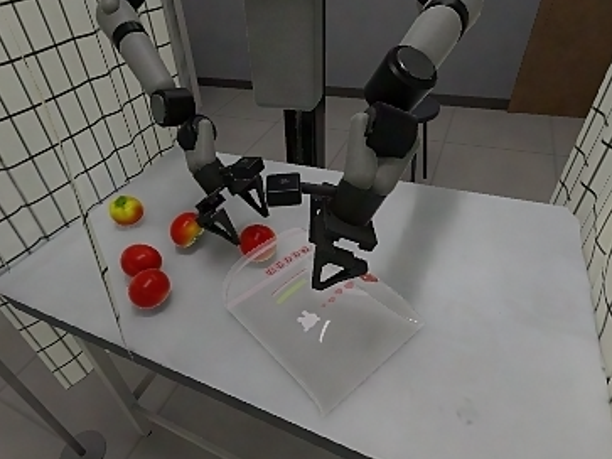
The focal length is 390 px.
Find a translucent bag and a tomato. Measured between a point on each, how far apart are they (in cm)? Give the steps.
Translucent bag: at (322, 348), depth ≈ 50.6 cm
Tomato: at (155, 291), depth ≈ 64.5 cm
Gap in the image plane ≈ 26.2 cm
Depth gap = 64.5 − 50.6 = 13.9 cm
Total distance = √(gap in the image plane² + depth gap²) = √(26.2² + 13.9²) = 29.7 cm
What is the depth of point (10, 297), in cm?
72.9
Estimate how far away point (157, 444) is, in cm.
122.2
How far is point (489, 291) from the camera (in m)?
0.634
